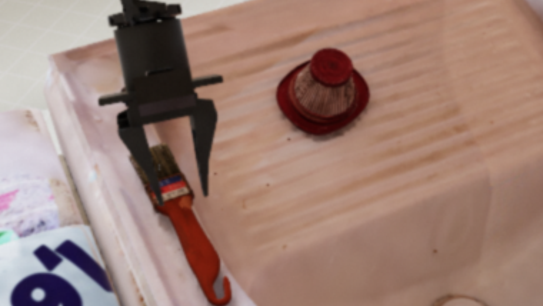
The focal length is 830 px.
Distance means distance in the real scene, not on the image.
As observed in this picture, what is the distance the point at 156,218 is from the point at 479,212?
0.39m

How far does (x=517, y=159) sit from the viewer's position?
3.104ft

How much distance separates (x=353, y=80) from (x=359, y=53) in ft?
0.19

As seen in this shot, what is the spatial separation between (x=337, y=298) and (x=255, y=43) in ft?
1.01

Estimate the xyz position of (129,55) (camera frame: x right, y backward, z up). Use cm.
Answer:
(-11.7, -69.5, 8.1)

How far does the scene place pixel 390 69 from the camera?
0.98 meters

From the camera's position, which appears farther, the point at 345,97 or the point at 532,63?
the point at 532,63

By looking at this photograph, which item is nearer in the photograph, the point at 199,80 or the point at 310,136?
the point at 199,80

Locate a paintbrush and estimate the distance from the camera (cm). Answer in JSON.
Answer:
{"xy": [202, 259], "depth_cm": 71.5}

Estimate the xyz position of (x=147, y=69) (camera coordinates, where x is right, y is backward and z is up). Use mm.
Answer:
(-101, -692, 69)

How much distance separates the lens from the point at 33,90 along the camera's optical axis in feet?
7.46

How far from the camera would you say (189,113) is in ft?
2.29

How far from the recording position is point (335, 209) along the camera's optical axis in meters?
0.89

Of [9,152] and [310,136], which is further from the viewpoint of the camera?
[310,136]

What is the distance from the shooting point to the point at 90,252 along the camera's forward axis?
769 mm

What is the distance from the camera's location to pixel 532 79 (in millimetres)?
1002

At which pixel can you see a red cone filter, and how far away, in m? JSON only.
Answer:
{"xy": [337, 92], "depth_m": 0.905}

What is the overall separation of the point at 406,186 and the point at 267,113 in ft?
0.57

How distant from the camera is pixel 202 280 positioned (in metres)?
0.70
